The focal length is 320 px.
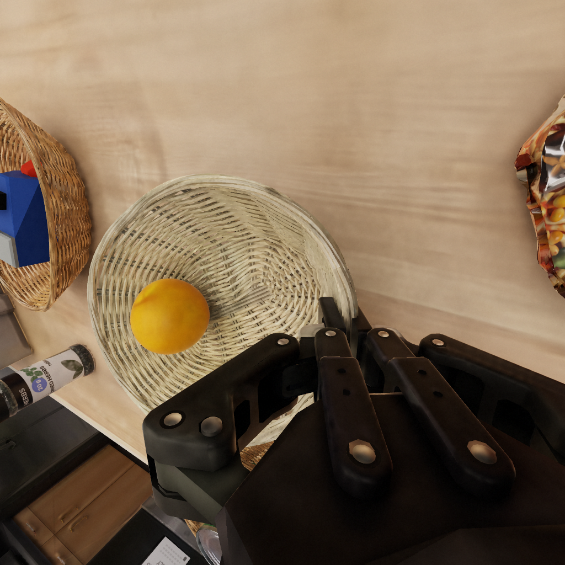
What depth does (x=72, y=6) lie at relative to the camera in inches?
11.04

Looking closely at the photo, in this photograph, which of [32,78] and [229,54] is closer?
[229,54]

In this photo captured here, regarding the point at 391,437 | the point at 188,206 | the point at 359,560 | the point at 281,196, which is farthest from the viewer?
the point at 188,206

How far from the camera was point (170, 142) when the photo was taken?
10.71 inches

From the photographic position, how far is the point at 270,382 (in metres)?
0.117

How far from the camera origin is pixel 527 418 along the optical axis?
0.339ft

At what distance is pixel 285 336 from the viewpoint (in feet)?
0.386

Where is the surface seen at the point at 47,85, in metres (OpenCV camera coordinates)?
(-0.242, -0.203, 0.328)

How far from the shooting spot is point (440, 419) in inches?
2.94

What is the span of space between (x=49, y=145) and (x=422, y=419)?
0.381 metres

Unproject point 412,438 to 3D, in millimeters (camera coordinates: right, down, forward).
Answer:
(32, 38, 77)

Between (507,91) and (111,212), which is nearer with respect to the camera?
(507,91)

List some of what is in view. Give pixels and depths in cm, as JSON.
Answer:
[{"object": "orange fruit", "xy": [158, 315], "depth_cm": 21.2}, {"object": "brown basket", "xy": [70, 257], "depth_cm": 33.4}, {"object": "pale yellow basket", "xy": [283, 224], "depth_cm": 16.5}]

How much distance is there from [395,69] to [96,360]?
0.484 meters

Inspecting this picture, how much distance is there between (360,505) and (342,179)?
189mm

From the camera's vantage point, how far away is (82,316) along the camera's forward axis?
17.09 inches

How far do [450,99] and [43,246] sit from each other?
1.294 ft

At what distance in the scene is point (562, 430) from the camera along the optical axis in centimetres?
7.9
